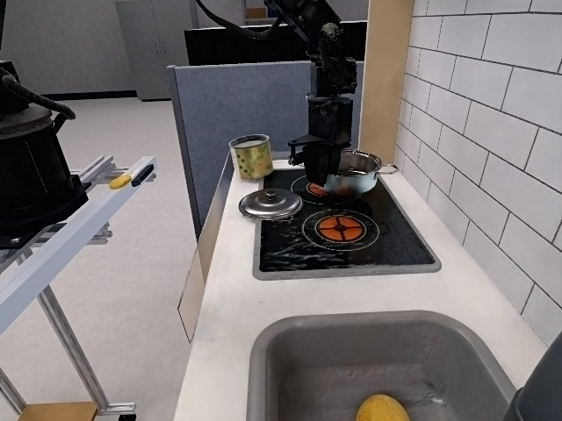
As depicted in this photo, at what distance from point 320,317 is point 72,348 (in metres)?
0.679

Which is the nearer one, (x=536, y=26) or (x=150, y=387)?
(x=536, y=26)

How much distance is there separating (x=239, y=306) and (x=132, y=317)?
1.063 metres

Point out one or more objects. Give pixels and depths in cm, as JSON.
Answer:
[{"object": "silver metal pot", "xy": [356, 166], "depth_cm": 49.3}, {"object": "tin can", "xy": [248, 166], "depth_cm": 53.0}, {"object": "silver metal lid", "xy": [265, 204], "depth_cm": 44.3}]

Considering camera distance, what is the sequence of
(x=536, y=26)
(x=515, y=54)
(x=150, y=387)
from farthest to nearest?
(x=150, y=387), (x=515, y=54), (x=536, y=26)

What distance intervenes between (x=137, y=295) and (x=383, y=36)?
4.016ft

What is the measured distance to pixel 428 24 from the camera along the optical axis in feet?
1.390

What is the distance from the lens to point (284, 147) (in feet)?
2.495

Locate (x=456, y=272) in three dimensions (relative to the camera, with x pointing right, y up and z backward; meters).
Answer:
(0.175, -0.062, -0.332)

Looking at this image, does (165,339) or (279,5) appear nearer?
(279,5)

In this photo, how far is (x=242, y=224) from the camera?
1.403ft

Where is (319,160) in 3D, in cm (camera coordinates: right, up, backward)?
(4.6, 5.9, -39.7)

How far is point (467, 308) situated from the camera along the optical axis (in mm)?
291

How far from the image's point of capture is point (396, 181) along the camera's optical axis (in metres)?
0.518

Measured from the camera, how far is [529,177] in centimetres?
26.6

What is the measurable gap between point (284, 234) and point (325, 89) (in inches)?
6.72

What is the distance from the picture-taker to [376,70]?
51.6 cm

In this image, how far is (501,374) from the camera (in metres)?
0.231
